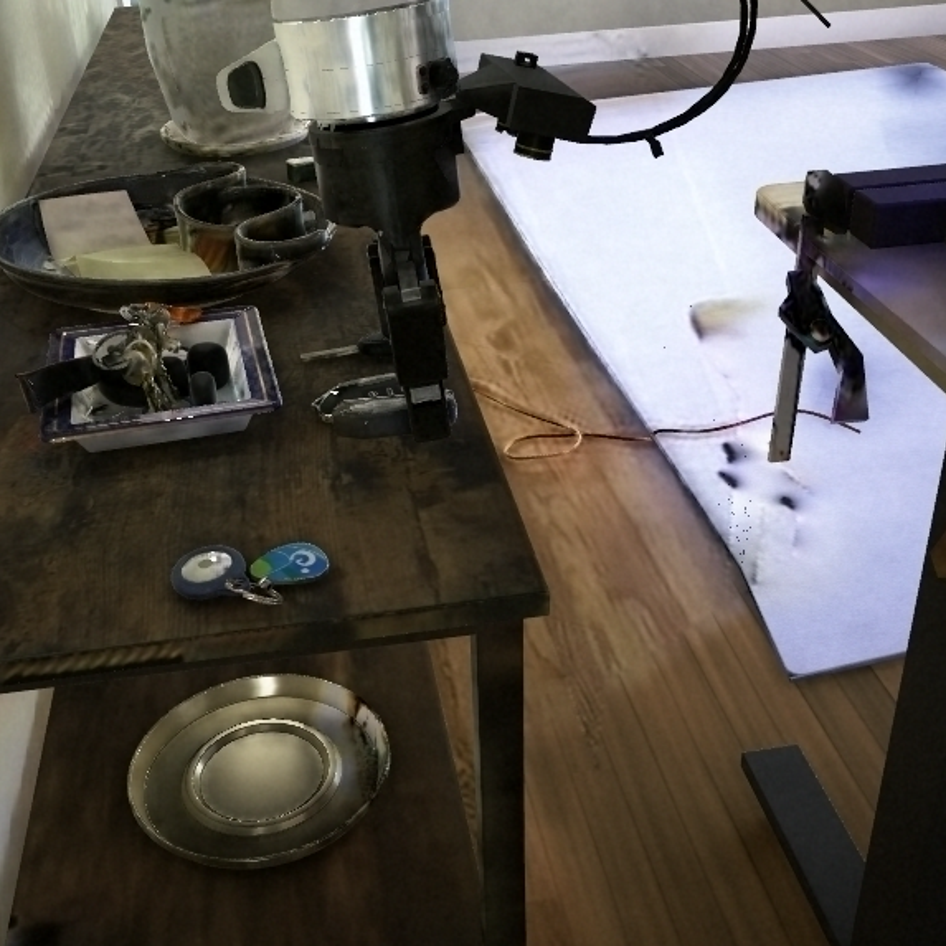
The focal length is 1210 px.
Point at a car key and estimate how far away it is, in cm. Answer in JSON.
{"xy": [385, 411], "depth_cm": 68.1}
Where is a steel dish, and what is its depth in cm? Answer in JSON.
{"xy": [193, 793], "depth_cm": 93.9}
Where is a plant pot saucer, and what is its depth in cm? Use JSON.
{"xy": [172, 129], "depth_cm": 134.8}
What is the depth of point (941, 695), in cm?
96.1
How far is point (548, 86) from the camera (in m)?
0.588
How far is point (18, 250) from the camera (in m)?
0.979
